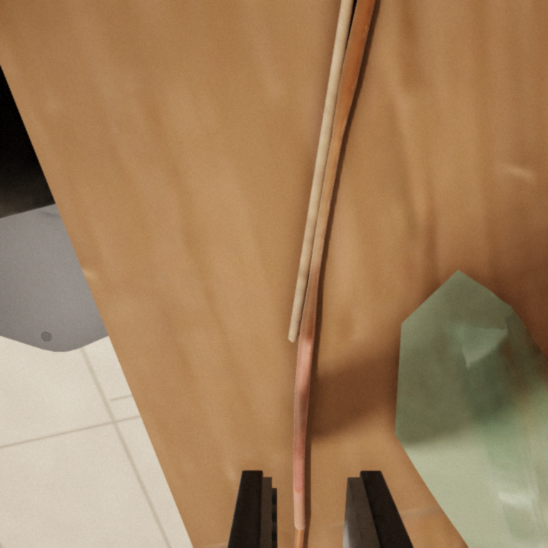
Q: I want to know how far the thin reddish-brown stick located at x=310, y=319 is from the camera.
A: 0.098 m.
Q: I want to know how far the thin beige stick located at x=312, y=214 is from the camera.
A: 0.091 m.
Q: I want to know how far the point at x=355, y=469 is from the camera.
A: 0.117 m.
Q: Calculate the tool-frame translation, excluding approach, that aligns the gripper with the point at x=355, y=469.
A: 0.015 m right / 0.012 m down.
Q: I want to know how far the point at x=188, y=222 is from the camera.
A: 0.095 m.
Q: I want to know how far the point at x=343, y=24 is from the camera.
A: 0.080 m.
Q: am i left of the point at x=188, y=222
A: Nope.
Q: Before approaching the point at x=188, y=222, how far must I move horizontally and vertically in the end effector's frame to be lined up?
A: 0.028 m left / 0.060 m up.
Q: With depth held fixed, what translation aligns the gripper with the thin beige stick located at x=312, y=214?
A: 0.001 m right / 0.063 m up.
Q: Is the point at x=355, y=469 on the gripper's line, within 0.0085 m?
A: Nope.
